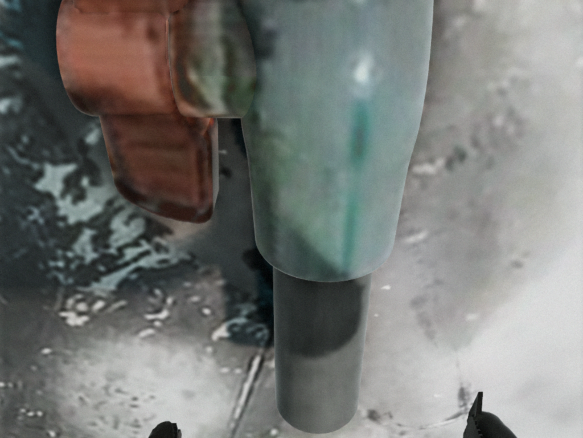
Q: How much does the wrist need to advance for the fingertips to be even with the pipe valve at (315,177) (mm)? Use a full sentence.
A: Ignoring sideways offset, the pipe valve at (315,177) is ahead of the fingertips along the approach axis by 20 mm.
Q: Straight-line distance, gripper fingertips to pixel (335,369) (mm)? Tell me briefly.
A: Pixel (335,369) sits 28 mm from the gripper's fingertips.
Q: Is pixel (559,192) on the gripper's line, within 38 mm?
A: No.
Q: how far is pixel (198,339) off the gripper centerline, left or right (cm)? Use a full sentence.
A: To be in line with pixel (198,339), the fingertips should slide 3.2 cm left.
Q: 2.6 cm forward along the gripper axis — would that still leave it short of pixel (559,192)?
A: Yes.
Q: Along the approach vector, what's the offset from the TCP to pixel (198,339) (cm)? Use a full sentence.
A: To be level with pixel (198,339), the gripper must still advance 5.3 cm.
